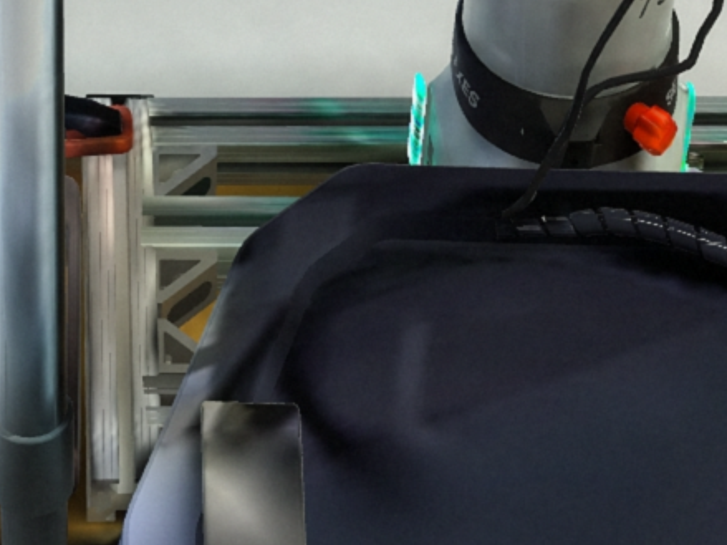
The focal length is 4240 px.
Tell me whether the point at (x=259, y=421) is closer to the camera than the point at (x=726, y=28). Write 1 for yes and 0 for no. Answer: 1
is the point at (x=719, y=414) behind the point at (x=217, y=35) depth-wise
Write 1 for yes and 0 for no. Answer: 0
For this image, determine the depth of the point at (x=113, y=70). Answer: 2.45 m
